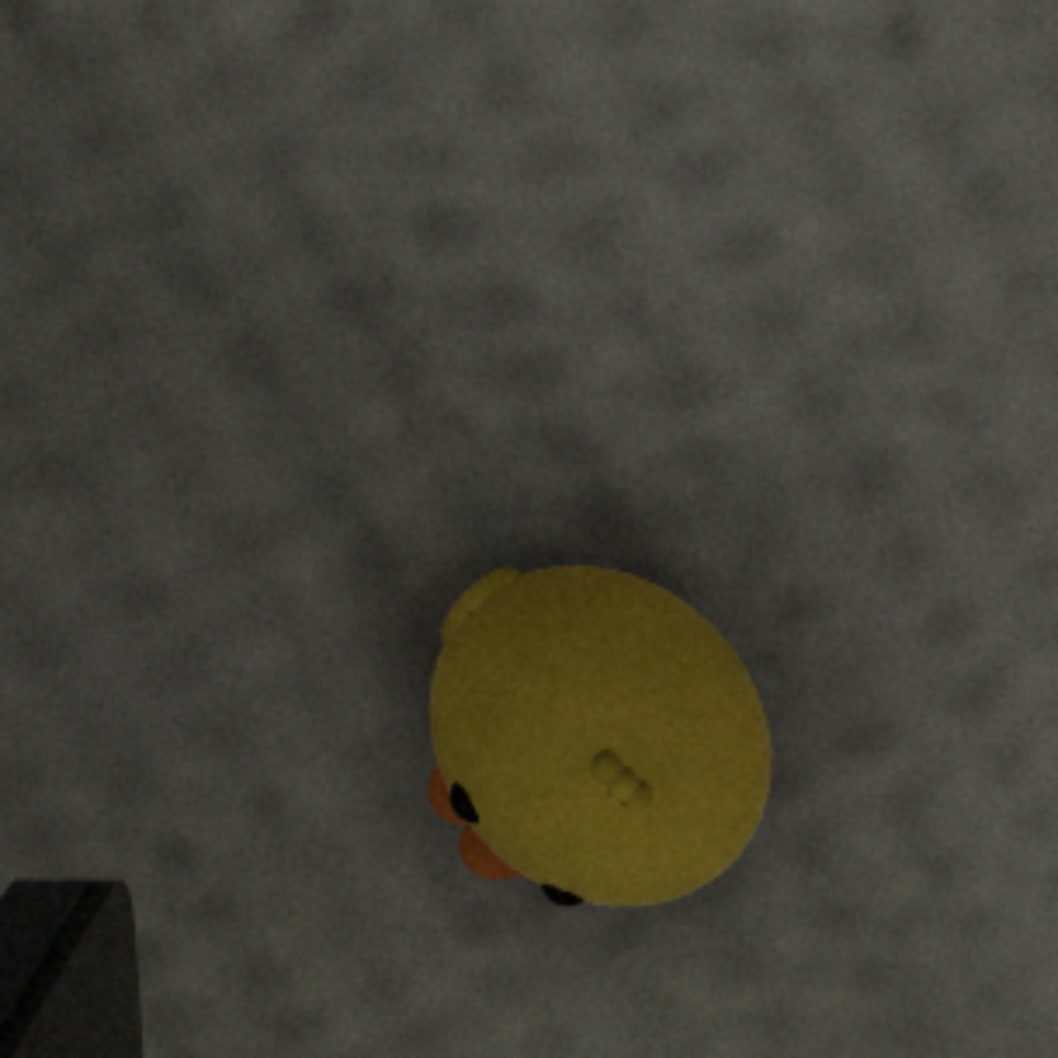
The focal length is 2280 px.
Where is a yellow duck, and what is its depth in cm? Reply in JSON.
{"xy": [650, 747], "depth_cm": 19.8}
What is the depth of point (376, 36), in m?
0.216
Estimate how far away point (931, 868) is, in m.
0.241
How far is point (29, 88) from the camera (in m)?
0.218
